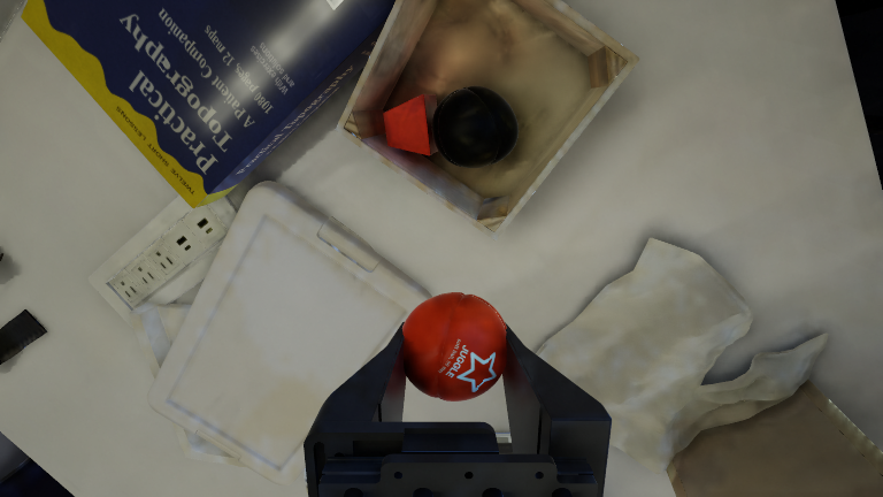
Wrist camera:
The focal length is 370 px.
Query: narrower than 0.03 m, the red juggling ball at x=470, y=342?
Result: No.
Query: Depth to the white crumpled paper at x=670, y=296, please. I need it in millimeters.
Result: Roughly 287 mm.
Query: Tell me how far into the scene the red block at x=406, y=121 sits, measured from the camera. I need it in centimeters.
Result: Roughly 25.5 cm.
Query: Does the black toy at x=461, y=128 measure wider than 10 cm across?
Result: No.
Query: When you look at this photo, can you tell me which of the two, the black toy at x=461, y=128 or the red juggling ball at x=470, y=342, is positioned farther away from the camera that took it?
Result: The black toy.
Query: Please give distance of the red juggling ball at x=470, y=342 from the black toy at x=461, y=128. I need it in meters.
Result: Roughly 0.139 m.
